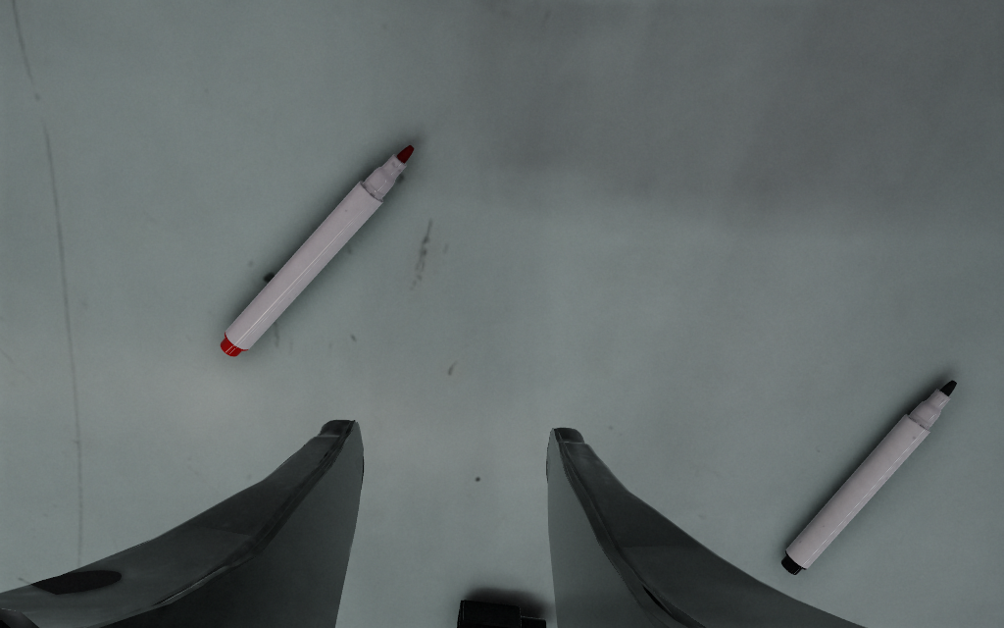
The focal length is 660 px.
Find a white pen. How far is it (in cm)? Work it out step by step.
Position in the image: (876, 474)
Edge pixels: (787, 570), (954, 381)
Size in pixels = sqrt((954 - 787)^2 + (570 - 381)^2) = 252 px
Actual size: about 8.9 cm
Depth = focal length * actual size / size in pixels = 660 * 8.9 / 252 = 23.3 cm
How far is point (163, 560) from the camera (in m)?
0.073
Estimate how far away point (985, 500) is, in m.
0.244
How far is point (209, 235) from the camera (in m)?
0.206
